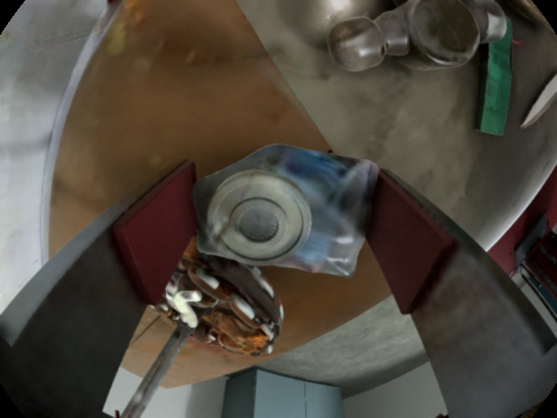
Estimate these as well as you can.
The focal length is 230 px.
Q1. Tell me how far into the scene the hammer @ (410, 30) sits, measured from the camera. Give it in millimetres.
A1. 72

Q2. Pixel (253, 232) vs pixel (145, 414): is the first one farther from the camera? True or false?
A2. False

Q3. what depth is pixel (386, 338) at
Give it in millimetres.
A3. 1172

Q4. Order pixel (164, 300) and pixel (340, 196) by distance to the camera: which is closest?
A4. pixel (340, 196)

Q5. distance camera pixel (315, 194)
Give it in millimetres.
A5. 67

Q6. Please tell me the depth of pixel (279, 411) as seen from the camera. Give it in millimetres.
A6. 1081

